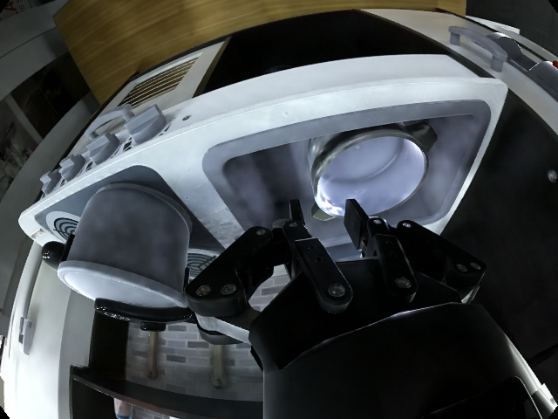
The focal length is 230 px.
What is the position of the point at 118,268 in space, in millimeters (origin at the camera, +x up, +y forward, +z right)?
(-41, 132, -111)

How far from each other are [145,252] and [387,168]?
0.280 meters

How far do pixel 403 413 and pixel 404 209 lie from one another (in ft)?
0.953

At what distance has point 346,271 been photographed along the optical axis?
9.0 centimetres

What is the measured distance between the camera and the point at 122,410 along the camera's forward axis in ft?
0.698

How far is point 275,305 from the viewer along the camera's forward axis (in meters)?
0.076

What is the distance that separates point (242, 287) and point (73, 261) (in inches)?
5.51

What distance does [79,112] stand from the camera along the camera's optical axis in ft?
1.839

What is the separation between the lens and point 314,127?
149mm

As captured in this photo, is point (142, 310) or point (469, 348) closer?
point (469, 348)

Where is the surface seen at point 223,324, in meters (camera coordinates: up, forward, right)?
(-0.041, 0.076, -0.020)

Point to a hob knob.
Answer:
(154,124)

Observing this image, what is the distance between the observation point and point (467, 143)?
0.540 ft

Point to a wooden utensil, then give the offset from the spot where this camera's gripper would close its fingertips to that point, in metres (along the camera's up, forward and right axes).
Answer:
[153, 360], offset (-0.263, 0.138, -0.249)

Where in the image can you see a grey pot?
(153, 236)

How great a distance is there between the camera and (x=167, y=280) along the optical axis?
6.38 inches

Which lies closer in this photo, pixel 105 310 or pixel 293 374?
pixel 293 374

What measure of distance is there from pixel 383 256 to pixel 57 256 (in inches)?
8.92

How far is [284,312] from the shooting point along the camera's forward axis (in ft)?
0.234

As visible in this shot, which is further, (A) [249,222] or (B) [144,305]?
(A) [249,222]
